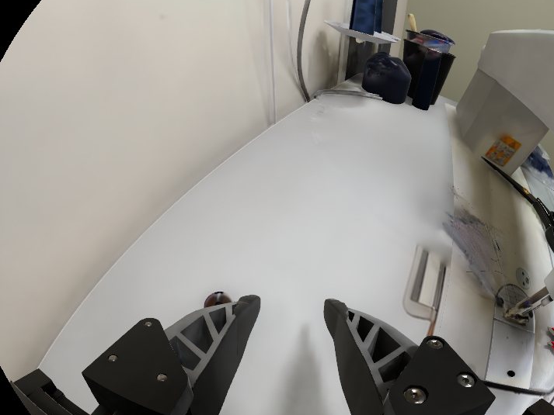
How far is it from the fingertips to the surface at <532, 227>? roughly 33.2 cm
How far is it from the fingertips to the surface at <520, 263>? roughly 24.9 cm
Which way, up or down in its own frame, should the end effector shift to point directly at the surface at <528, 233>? up
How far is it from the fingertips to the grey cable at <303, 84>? roughly 35.4 cm
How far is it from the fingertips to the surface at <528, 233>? roughly 31.1 cm
